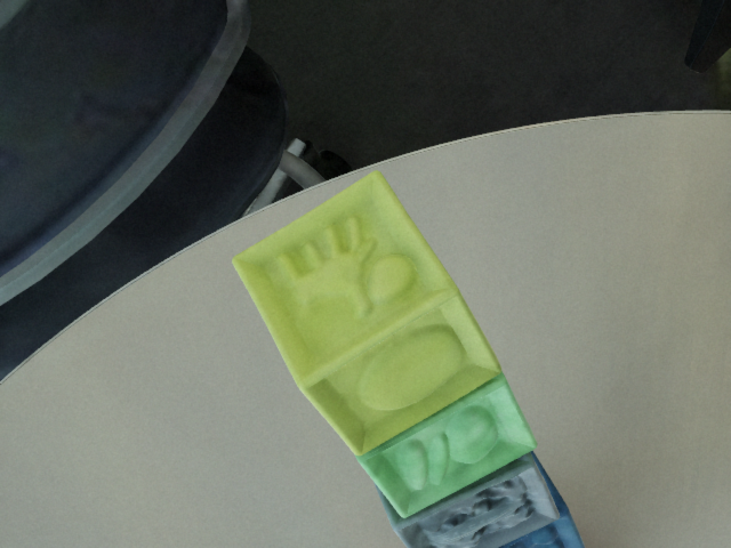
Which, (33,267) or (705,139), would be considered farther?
(33,267)

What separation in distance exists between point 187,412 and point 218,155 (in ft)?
2.37

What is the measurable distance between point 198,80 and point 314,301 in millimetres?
882

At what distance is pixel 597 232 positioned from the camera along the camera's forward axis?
2.332 feet

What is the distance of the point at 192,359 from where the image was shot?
0.74 m

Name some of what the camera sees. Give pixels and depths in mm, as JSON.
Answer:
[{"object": "yellow green block", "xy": [386, 346], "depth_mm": 411}]

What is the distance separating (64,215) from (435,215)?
56.4cm

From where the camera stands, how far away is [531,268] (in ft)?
2.33

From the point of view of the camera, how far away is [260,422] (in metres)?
0.71

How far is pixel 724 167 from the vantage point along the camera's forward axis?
0.71 metres

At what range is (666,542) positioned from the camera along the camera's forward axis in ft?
2.05

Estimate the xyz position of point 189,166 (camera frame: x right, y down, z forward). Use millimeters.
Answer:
(-178, -109, 1428)

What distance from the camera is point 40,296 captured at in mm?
1401

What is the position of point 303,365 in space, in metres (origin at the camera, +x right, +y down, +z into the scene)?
(-0.018, 0.026, 0.404)

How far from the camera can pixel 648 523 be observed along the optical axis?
63.1cm

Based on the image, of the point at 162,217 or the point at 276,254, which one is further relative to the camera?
the point at 162,217

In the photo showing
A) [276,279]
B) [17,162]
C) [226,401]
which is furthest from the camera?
[17,162]

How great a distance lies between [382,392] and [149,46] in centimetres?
86.8
